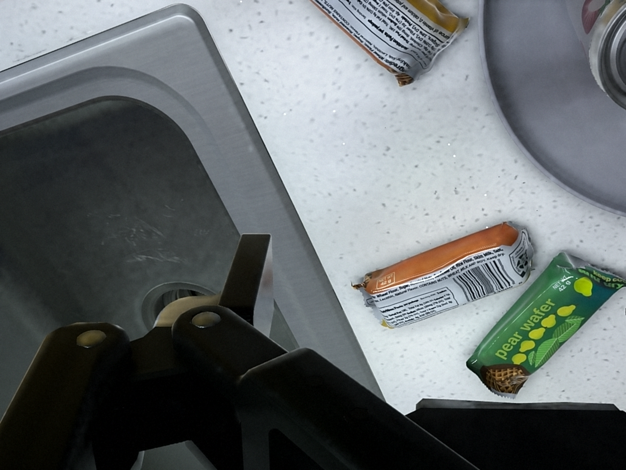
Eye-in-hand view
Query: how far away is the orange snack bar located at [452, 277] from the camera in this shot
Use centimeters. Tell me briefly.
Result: Looks like 42.7 centimeters.
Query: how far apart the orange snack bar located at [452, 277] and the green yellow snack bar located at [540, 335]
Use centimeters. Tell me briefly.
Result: I get 8.0 centimeters.
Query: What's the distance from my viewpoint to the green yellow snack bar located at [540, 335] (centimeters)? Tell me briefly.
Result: 45.0 centimeters or so.
